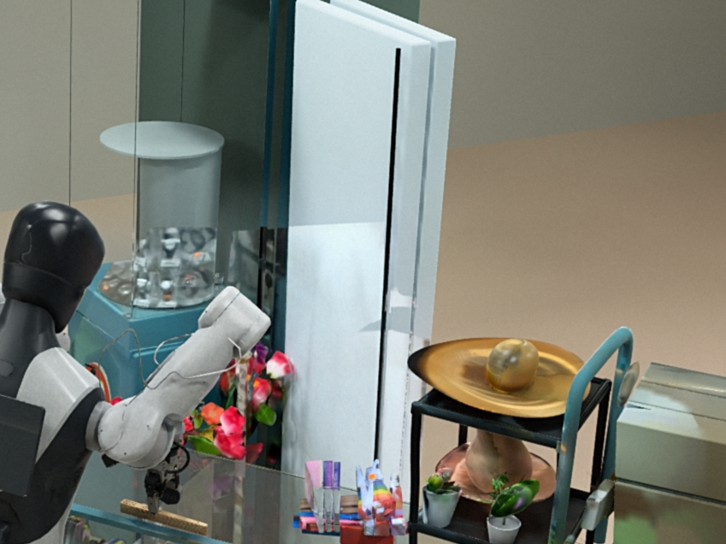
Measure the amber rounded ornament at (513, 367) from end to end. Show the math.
Physical size ≈ 10.2 cm
Edge pixels: (513, 338), (513, 391)
Size in the image = 391 - 338 = 53 px
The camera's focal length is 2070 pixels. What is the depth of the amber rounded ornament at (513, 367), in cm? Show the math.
Depth = focal length · physical size / size in the image = 2070 · 10.2 / 53 = 398.4 cm
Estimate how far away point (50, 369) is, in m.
3.896
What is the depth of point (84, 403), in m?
3.910
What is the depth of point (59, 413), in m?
3.880
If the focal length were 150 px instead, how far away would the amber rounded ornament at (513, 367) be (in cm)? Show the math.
Depth = focal length · physical size / size in the image = 150 · 10.2 / 53 = 28.9 cm
